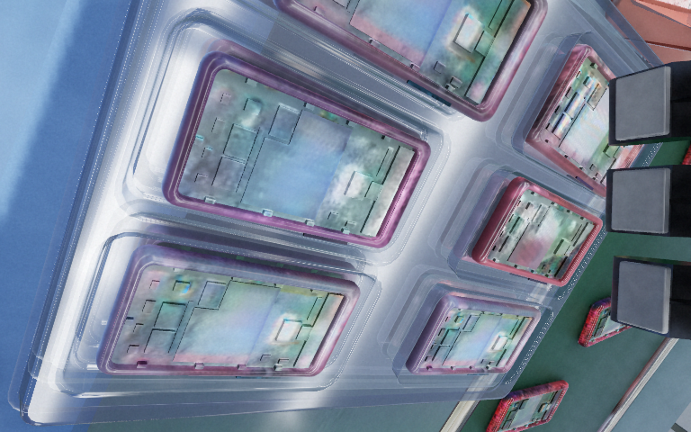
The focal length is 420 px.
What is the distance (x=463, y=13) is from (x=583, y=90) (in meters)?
0.121

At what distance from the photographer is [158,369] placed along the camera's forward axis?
198 millimetres

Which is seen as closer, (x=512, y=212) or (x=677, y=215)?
(x=677, y=215)

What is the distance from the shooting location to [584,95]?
0.266 metres

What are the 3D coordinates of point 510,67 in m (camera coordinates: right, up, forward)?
(0.081, 0.072, 0.205)

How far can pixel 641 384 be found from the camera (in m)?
0.700

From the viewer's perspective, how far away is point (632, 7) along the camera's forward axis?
266mm

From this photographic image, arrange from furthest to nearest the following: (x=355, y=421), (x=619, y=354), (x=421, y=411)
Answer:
(x=619, y=354), (x=421, y=411), (x=355, y=421)

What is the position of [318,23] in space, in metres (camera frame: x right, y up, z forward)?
(-0.010, 0.076, 0.166)

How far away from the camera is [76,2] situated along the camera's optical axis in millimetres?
706

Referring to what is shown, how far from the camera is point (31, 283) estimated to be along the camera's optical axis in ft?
2.791

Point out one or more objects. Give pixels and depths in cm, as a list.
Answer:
- red framed board [552,255]: 32.6 cm

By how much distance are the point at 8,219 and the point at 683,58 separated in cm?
100.6

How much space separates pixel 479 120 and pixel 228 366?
0.182 metres

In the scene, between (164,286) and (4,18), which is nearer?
(164,286)

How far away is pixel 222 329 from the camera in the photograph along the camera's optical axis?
0.209 meters

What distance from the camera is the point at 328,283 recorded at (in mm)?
228

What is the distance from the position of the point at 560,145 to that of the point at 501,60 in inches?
3.88
